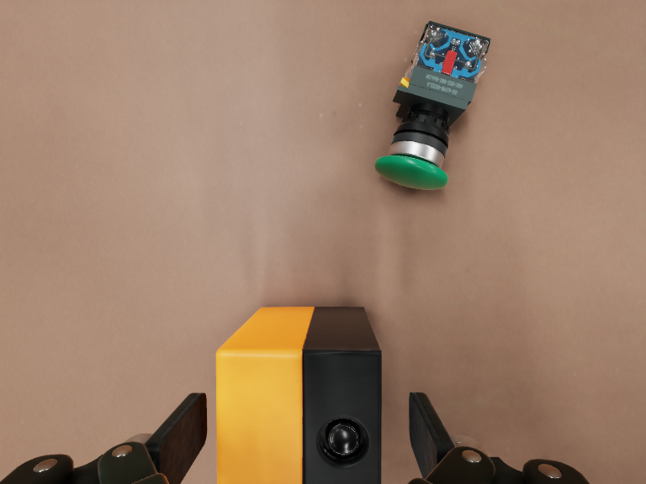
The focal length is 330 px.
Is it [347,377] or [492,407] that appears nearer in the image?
[347,377]

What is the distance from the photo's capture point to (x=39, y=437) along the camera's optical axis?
0.698 ft

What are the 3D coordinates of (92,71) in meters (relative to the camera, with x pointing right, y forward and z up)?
(-0.142, 0.206, 0.105)

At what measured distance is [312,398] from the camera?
0.412 ft

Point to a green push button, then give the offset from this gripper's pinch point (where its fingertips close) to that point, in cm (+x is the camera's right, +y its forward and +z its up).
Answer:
(431,87), offset (6.0, 1.2, 15.1)

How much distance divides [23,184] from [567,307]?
34.2cm

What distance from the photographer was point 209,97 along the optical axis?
20.4cm

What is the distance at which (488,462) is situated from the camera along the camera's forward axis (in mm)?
92

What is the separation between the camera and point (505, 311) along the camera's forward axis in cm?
20.0

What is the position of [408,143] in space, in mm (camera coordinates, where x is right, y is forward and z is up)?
(43, 169, 50)

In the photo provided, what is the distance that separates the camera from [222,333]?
0.207 meters

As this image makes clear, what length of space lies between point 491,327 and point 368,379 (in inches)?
4.46

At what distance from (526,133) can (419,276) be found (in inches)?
4.14

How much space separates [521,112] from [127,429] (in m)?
0.310

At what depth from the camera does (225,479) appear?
12.8cm

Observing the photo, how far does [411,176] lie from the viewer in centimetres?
17.1

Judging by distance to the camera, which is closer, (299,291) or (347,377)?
(347,377)
